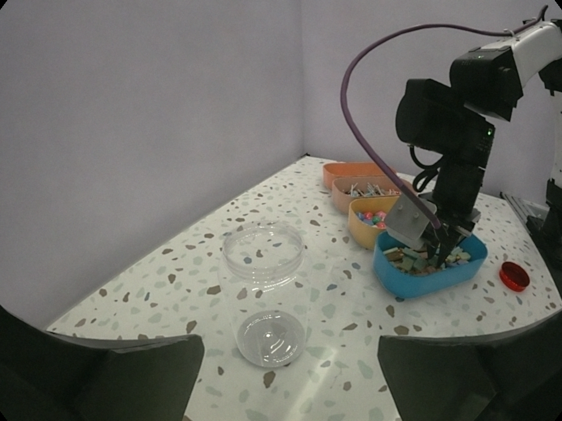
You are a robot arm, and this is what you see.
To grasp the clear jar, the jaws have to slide left.
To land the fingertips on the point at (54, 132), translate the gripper 0.30 m left, 0.12 m up and 0.15 m forward.
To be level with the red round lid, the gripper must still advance 0.13 m.
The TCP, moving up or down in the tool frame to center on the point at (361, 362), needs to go 0.12 m down.
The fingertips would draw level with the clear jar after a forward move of 0.04 m.
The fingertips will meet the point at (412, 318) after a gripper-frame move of 0.15 m right, 0.11 m down and 0.11 m forward.
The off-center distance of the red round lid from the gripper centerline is 0.40 m right.
